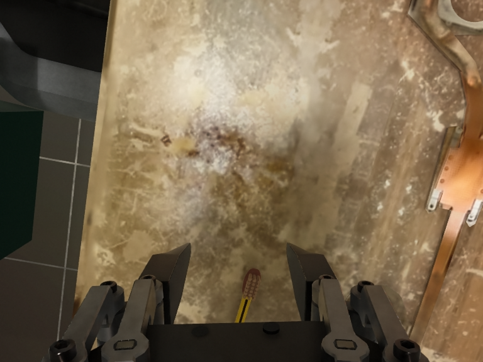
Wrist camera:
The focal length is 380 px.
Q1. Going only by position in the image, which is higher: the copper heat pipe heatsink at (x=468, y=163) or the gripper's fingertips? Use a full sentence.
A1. In the image, the copper heat pipe heatsink at (x=468, y=163) appears higher than the gripper's fingertips.

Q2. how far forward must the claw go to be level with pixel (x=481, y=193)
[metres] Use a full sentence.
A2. The gripper's remaining advance to be level with pixel (x=481, y=193) is 0.049 m.

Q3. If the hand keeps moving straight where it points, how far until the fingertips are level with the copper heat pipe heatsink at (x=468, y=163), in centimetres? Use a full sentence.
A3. Measured along the approach axis, the fingertips are short of the copper heat pipe heatsink at (x=468, y=163) by 4.9 cm.

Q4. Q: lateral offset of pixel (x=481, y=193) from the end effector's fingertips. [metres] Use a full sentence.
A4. For the fingers to line up with pixel (x=481, y=193), the hand should shift 0.157 m to the right.

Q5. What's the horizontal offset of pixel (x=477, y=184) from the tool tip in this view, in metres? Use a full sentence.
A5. Compared with the fingertips, pixel (x=477, y=184) sits off to the side by 0.153 m to the right.

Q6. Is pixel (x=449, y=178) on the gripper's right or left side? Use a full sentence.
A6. The side of the gripper that pixel (x=449, y=178) is on is the right.

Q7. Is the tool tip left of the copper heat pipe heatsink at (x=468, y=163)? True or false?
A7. True

